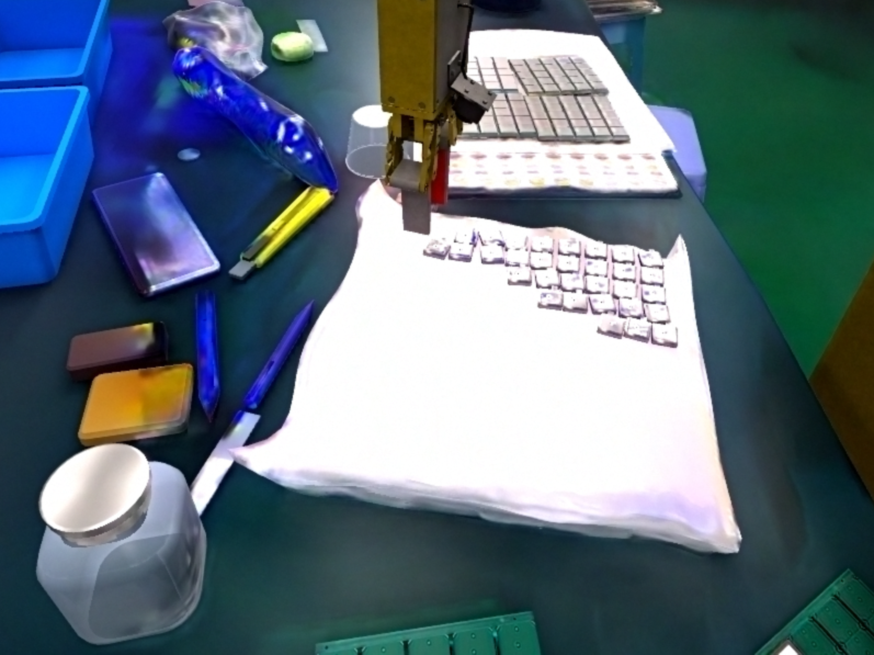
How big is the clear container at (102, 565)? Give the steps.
True size ≈ 9.1 cm
Edges: (41, 541), (206, 547)
Size in pixels = sqrt((206 - 41)^2 + (547 - 541)^2) = 165 px
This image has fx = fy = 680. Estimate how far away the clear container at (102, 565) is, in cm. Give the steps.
Depth = focal length * true size / size in pixels = 680 * 9.1 / 165 = 37.5 cm
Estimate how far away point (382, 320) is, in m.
0.553
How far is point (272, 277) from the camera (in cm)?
63.2
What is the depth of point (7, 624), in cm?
39.0
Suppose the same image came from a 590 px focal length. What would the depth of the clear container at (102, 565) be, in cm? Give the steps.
Depth = focal length * true size / size in pixels = 590 * 9.1 / 165 = 32.5 cm
